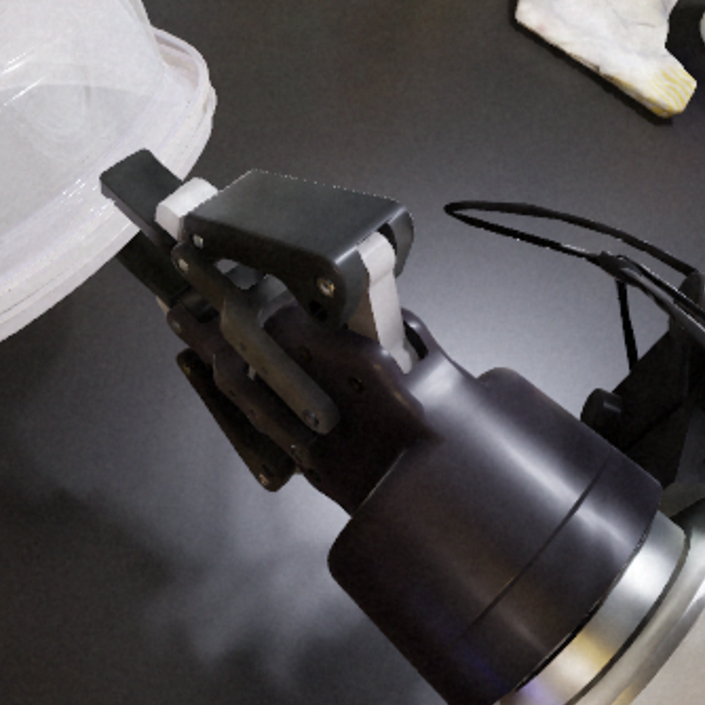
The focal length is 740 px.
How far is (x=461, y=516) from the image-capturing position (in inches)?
6.98

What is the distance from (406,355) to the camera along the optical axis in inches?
7.49

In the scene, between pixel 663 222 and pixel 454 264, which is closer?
pixel 454 264

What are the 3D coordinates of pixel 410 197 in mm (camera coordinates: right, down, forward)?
(34, -96, 457)

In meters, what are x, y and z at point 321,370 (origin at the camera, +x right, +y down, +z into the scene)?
(-0.009, 0.004, 0.196)

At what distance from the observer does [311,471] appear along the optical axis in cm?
24.0

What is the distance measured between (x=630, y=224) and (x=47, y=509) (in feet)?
1.245

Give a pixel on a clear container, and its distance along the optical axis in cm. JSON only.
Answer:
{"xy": [13, 62], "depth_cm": 19.4}

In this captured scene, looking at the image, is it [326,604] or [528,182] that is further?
[528,182]

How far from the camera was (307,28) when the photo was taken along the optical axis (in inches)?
19.87

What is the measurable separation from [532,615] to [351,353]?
2.59 inches

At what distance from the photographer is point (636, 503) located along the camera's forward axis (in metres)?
0.185

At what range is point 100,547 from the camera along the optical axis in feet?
1.067

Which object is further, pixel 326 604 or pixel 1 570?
pixel 326 604

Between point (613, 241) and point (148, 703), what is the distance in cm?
36.1

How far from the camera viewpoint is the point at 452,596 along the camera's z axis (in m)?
0.178

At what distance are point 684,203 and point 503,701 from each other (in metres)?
0.409

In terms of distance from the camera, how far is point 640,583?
180 millimetres
